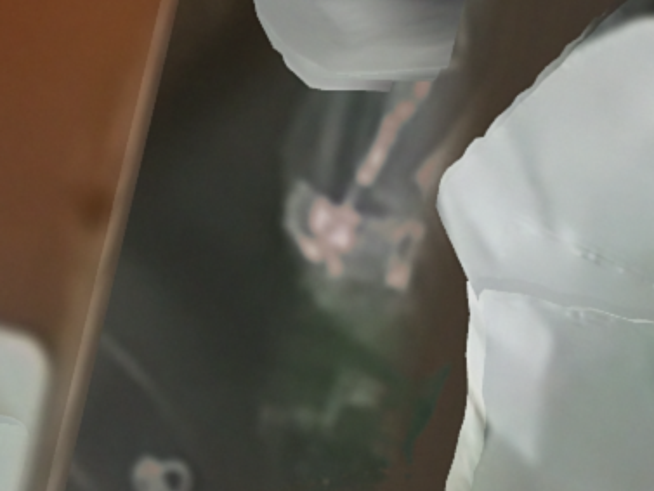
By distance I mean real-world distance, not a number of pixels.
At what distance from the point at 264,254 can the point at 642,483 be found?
97mm

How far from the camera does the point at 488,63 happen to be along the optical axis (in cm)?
34.9

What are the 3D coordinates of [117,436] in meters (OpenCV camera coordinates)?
(-0.044, 0.040, 0.335)

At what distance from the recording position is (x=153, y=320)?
13.32 inches

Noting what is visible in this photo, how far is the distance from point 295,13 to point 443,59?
0.016 metres

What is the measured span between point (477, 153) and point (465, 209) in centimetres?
1.1

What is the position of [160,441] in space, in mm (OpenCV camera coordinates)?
(-35, 41, 335)

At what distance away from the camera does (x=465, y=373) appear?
0.339 m

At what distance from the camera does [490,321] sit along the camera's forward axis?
0.293 metres

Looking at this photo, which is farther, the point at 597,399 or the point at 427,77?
the point at 597,399

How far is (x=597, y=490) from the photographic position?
289 millimetres

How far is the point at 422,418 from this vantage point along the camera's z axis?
0.338 meters

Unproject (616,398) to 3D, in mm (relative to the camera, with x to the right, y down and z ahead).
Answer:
(53, 28, 292)

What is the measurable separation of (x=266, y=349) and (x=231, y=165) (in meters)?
0.041

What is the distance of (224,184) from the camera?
0.343 m

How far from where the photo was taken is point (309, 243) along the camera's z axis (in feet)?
1.122

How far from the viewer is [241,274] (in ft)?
1.117

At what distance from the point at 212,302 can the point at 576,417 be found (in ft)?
0.287
